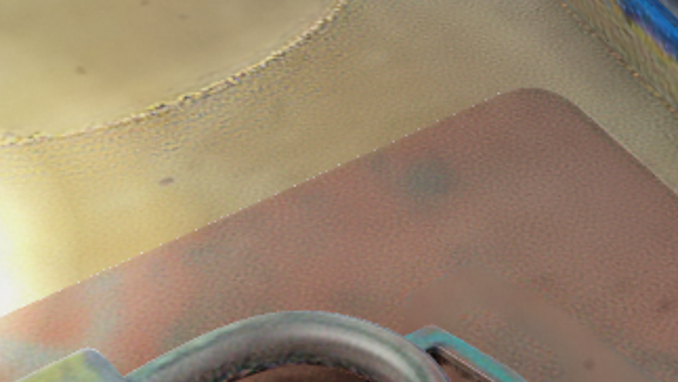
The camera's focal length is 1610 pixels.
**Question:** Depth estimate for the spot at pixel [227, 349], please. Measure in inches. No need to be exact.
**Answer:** It's about 8 in away.

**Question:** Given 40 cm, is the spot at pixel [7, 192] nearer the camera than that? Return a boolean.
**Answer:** True

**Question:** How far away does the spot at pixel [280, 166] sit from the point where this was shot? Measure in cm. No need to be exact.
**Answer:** About 24 cm.

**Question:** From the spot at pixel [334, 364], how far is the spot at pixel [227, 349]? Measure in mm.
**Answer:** About 13 mm.

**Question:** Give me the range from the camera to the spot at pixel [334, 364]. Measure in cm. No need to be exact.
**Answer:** Somewhere near 20 cm.

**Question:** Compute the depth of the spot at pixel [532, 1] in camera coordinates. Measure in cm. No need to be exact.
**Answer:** Looks like 27 cm.

